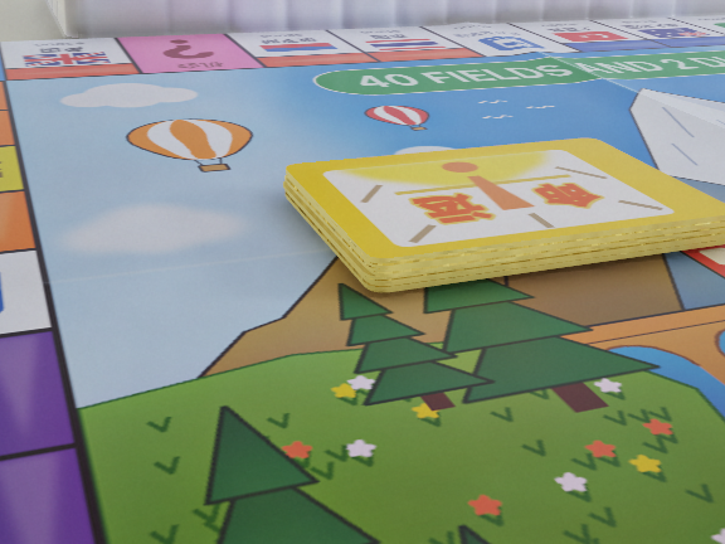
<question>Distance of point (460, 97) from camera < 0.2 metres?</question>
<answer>no</answer>
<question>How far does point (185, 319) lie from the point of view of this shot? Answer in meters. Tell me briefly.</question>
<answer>The range from the camera to point (185, 319) is 0.144 metres.</answer>
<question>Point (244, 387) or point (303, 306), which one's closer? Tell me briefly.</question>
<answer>Of point (303, 306) and point (244, 387), nearest the camera position is point (244, 387).</answer>
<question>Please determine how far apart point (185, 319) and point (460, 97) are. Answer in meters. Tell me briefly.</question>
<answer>The estimated distance from point (460, 97) to point (185, 319) is 0.145 metres.</answer>
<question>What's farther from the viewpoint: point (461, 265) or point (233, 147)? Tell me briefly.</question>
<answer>Between point (461, 265) and point (233, 147), the more distant from the lens is point (233, 147).</answer>
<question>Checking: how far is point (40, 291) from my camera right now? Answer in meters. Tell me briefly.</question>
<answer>The estimated depth of point (40, 291) from the camera is 0.150 metres.</answer>
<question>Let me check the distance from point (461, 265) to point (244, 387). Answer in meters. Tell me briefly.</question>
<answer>The direct distance between point (461, 265) and point (244, 387) works out to 0.044 metres.</answer>
